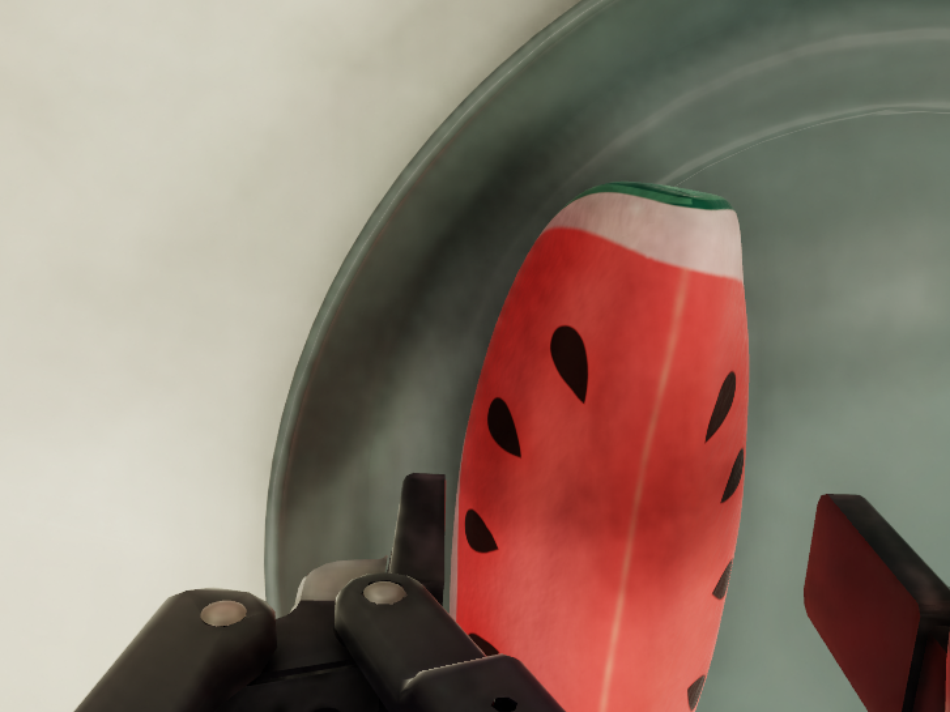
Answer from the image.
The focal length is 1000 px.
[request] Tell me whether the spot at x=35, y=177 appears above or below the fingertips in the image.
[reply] above
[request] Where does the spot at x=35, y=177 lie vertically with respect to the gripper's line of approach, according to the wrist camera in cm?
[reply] 5 centimeters up
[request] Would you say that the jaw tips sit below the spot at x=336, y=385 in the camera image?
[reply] yes
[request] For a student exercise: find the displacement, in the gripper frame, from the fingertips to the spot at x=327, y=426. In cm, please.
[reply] 5 centimeters left, 1 centimeter up, 2 centimeters forward
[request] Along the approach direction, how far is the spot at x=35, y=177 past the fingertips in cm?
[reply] 5 centimeters
